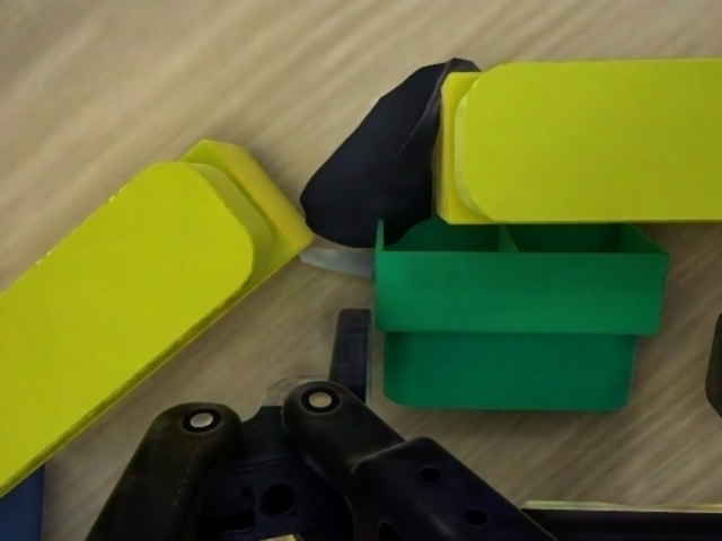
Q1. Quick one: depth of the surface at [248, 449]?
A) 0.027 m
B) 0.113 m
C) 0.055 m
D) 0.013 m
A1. B)

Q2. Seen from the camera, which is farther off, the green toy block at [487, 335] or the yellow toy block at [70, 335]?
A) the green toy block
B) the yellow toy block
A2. A)

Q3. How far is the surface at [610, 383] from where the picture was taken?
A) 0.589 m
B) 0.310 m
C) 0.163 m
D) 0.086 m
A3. C)

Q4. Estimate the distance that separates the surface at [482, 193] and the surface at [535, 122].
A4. 0.015 m

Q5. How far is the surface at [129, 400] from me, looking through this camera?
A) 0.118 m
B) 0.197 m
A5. B)

